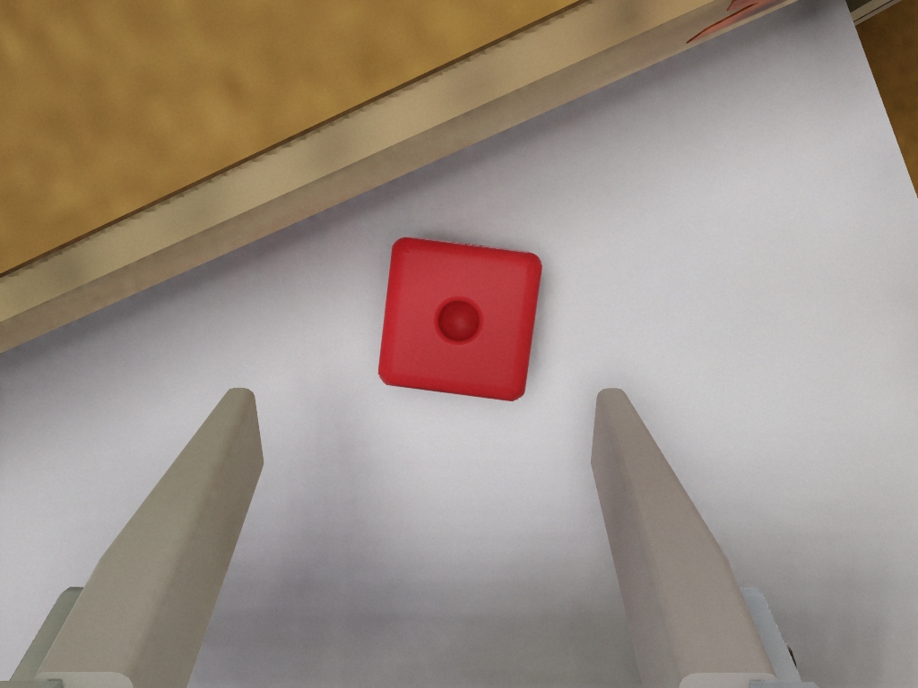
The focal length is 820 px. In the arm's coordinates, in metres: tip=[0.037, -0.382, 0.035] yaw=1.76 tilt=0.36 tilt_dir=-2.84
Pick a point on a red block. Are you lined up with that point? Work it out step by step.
Red block: pixel (473, 326)
Where the gripper would land: (442, 378)
Error right in the image ≈ 0.008 m
Error up in the image ≈ 0.017 m
Image right, in the arm's axes = (cos(yaw), sin(yaw)) = (cos(1.76), sin(1.76)) = (-0.188, 0.982)
Image up, in the arm's axes = (-sin(yaw), cos(yaw)) = (-0.982, -0.188)
Move = error right × image right + error up × image up = 0.008 × (-0.188, 0.982) + 0.017 × (-0.982, -0.188) = (-0.018, 0.005) m
Goal = tip + move = (0.037, -0.382) + (-0.018, 0.005) = (0.019, -0.377) m
Distance to move = √((-0.018)² + 0.005²) = 0.019 m
Lined up (within 0.02 m)? 0.019 < 0.02, so yes
